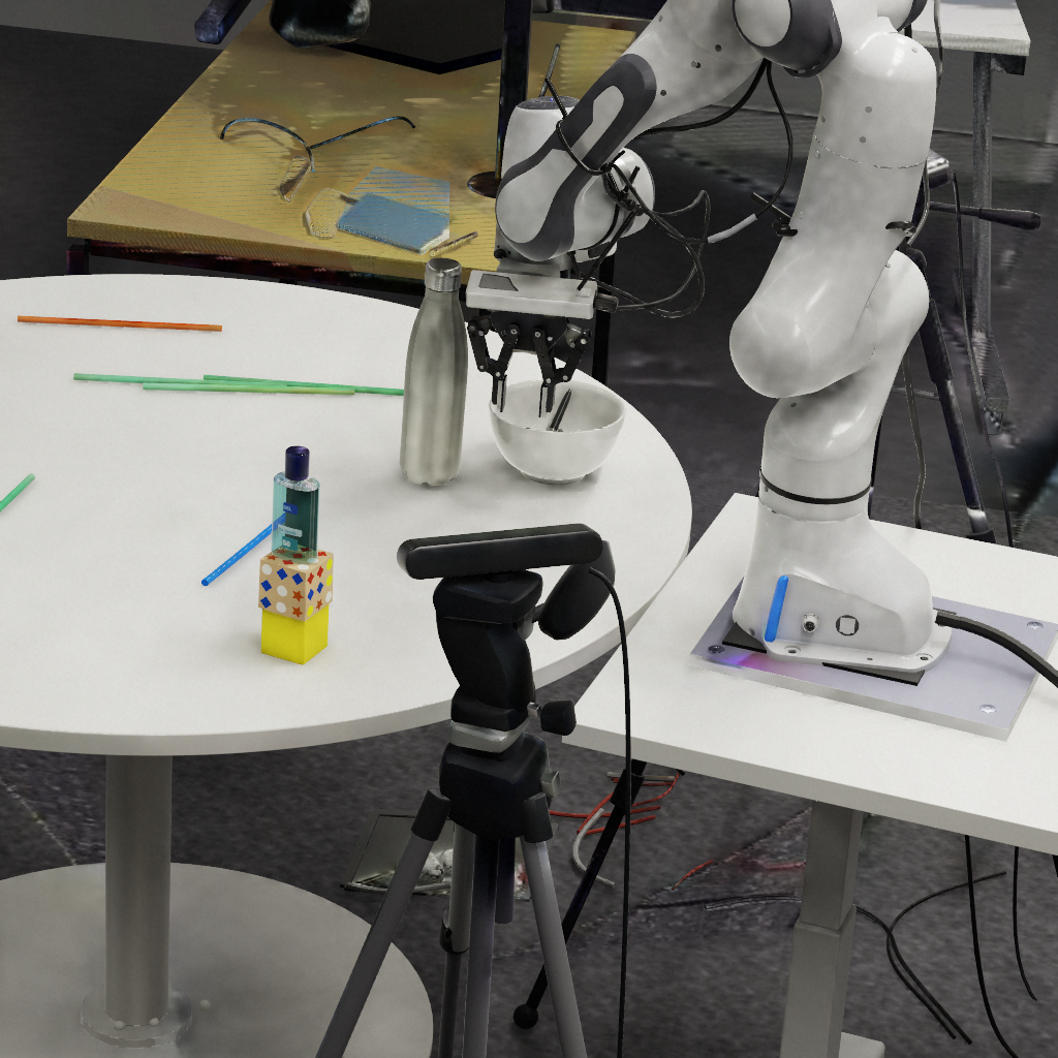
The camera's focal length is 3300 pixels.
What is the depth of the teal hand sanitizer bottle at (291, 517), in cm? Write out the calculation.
Real size ≈ 4.8 cm
Edges: (271, 517), (319, 518)
Size in the image = sqrt((319 - 271)^2 + (518 - 517)^2) = 48 px
Distance = focal length * real size / size in the image = 3300 * 4.8 / 48 = 330.0 cm
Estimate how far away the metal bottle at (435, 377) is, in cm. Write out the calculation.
Real size ≈ 22.1 cm
Edges: (427, 483), (442, 291)
Size in the image = sqrt((442 - 427)^2 + (483 - 291)^2) = 193 px
Distance = focal length * real size / size in the image = 3300 * 22.1 / 193 = 377.9 cm
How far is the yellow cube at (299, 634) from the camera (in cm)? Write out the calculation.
Real size ≈ 6.7 cm
Edges: (261, 634), (327, 634)
Size in the image = 327 - 261 = 66 px
Distance = focal length * real size / size in the image = 3300 * 6.7 / 66 = 335.0 cm
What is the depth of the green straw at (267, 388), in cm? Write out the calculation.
Real size ≈ 24.7 cm
Edges: (142, 386), (354, 391)
Size in the image = sqrt((354 - 142)^2 + (391 - 386)^2) = 212 px
Distance = focal length * real size / size in the image = 3300 * 24.7 / 212 = 384.5 cm
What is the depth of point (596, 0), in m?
4.63
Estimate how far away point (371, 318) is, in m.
4.10
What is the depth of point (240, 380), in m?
3.89
